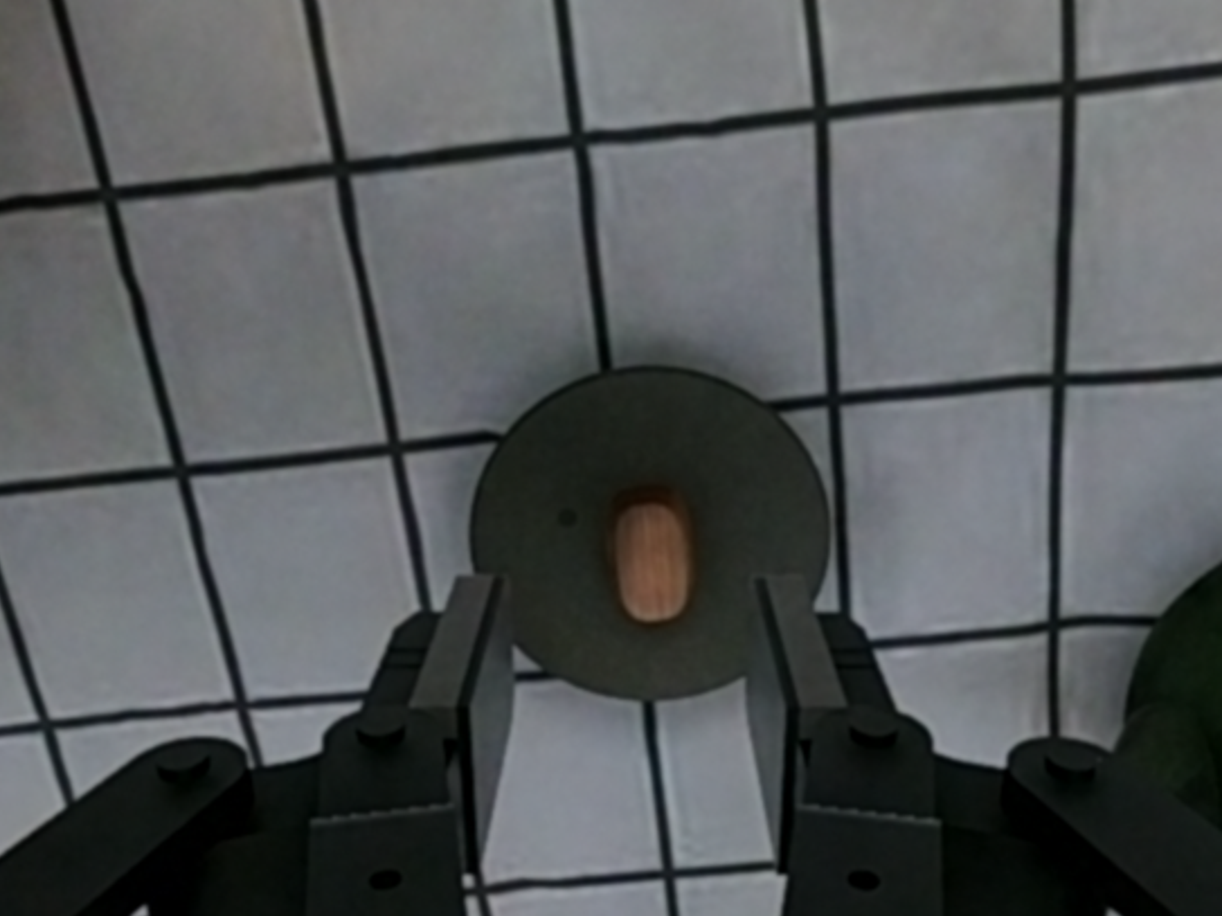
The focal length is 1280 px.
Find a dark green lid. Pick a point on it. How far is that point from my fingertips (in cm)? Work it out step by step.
Where the fingertips would meet: at (629, 660), depth ≈ 16.9 cm
Dark green lid: at (635, 602), depth ≈ 20.8 cm
Forward = object depth - fingertip depth = 20.8 - 16.9 = 3.9 cm
Right of the fingertips ≈ 0.1 cm
Down from the fingertips ≈ -0.5 cm
Distance = √(forward² + right² + down²) = √(3.9² + 0.1² + (-0.5)²) = 3.9 cm
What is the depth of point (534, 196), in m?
0.205
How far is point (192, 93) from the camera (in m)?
0.199
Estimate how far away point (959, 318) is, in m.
0.211
